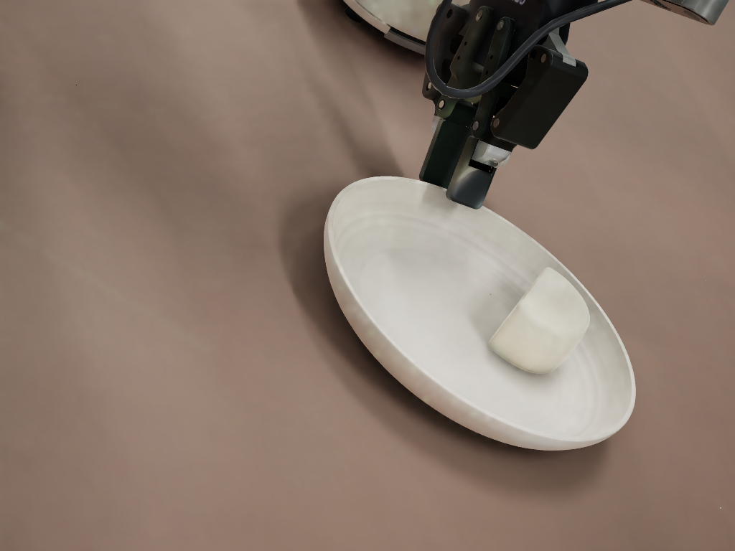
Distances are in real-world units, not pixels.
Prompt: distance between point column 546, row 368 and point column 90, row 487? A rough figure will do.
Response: about 1 foot

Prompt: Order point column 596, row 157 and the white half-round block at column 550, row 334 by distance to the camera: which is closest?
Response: the white half-round block at column 550, row 334

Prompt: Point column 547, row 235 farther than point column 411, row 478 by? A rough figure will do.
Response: about 1 foot

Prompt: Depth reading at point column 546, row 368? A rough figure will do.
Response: about 4 feet

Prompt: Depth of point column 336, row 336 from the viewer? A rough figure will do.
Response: about 4 feet

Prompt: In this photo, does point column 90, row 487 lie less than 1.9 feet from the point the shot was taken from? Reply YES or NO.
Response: NO

